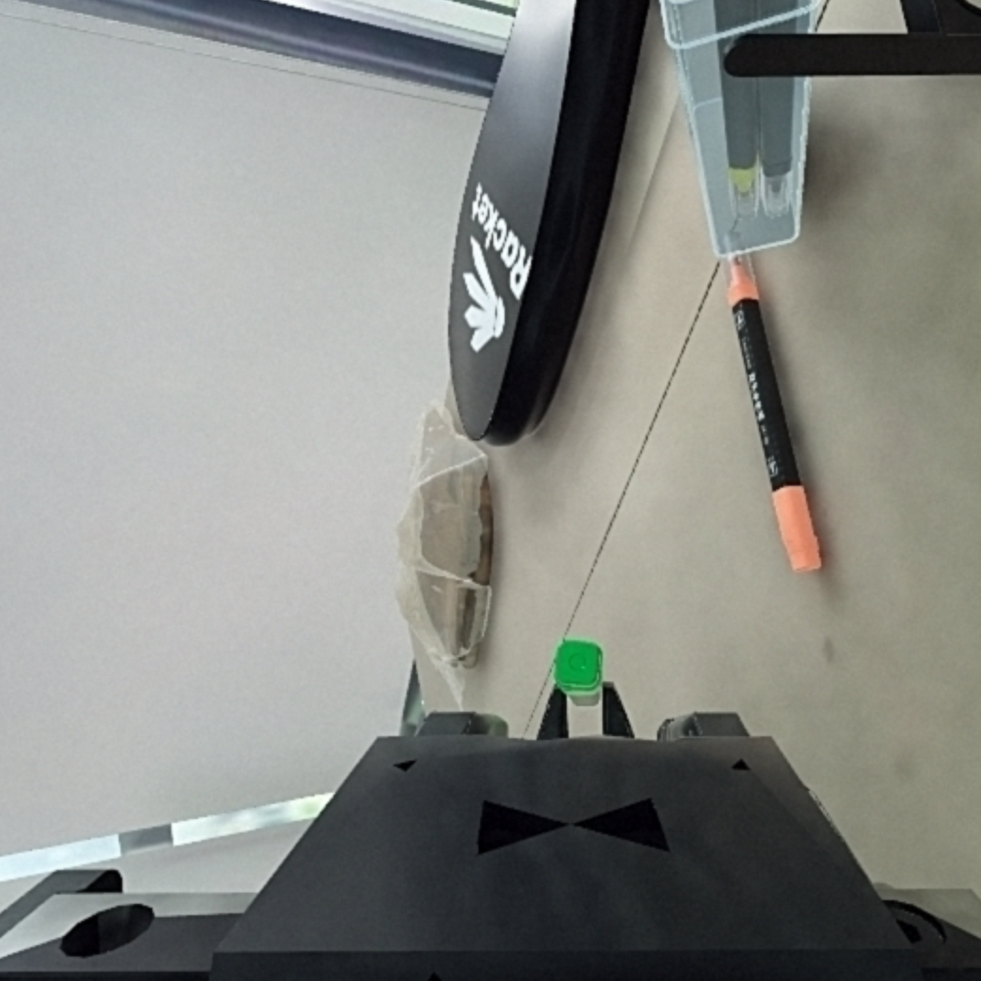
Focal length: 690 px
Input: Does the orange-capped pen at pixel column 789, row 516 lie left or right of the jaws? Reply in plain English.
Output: For the orange-capped pen at pixel column 789, row 516, it's right.
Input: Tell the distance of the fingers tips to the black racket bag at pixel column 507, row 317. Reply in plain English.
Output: Close to 36.8 cm.
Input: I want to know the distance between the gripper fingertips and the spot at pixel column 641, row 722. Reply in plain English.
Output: That's about 28.3 cm.
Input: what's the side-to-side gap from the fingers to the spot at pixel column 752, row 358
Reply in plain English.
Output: Best guess: 6.9 cm right.
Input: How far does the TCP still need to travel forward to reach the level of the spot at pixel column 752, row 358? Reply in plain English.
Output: About 15.8 cm.
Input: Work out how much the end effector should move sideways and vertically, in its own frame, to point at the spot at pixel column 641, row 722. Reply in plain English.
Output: Go 3.1 cm right and 9.9 cm down.
